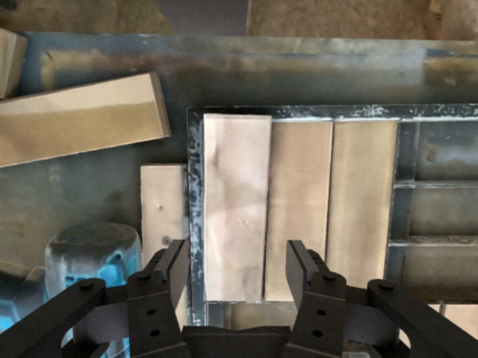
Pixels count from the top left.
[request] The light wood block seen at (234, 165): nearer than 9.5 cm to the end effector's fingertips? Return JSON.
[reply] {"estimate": true}
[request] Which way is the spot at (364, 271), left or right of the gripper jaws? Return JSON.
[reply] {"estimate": "right"}
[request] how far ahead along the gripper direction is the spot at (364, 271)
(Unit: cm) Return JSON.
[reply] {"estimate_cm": 7.4}
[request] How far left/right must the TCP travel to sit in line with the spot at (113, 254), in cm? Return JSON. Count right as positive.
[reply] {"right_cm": -8.1}
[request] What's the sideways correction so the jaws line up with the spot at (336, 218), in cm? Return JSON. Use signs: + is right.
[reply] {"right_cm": 7.6}
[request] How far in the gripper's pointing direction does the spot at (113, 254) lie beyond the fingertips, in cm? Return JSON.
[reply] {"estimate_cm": 3.7}
